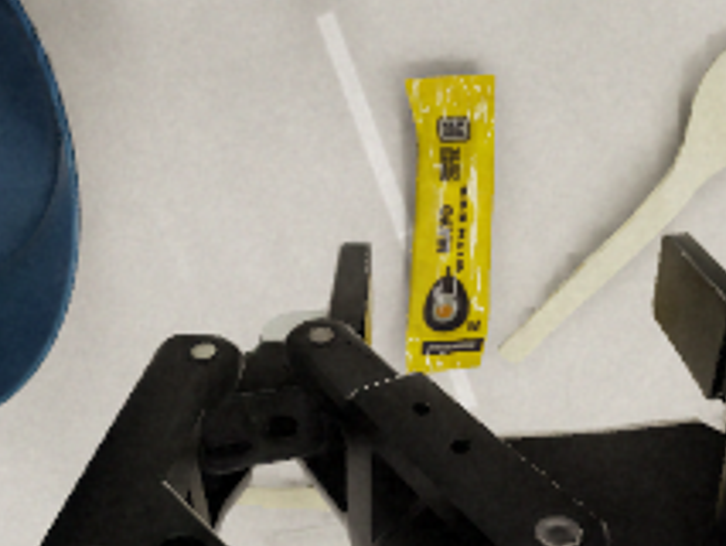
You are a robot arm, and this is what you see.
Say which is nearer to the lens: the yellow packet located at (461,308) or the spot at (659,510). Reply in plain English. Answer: Pretty sure it's the spot at (659,510).
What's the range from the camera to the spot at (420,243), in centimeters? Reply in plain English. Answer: Around 23.9 cm.
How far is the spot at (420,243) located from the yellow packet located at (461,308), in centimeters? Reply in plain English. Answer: ~2.8 cm
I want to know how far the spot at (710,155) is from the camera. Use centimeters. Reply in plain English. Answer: Its depth is about 23.0 cm.
